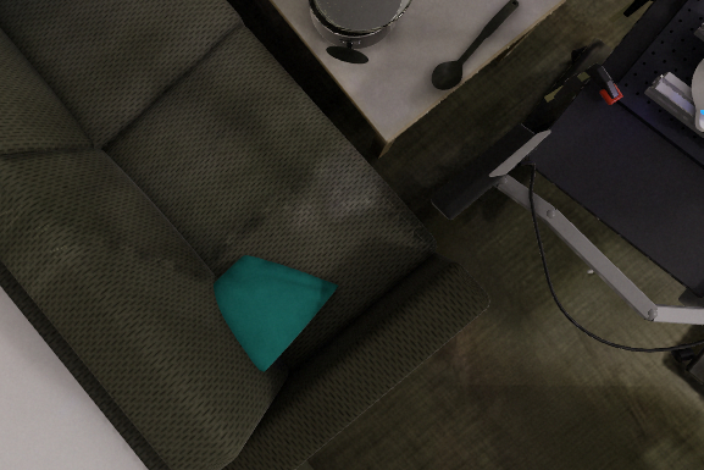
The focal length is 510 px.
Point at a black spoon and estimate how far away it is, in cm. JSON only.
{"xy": [447, 70], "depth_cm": 127.5}
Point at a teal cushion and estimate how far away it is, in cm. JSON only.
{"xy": [253, 315], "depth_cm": 119.5}
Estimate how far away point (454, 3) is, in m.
1.28
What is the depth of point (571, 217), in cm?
167.9
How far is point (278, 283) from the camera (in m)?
1.24
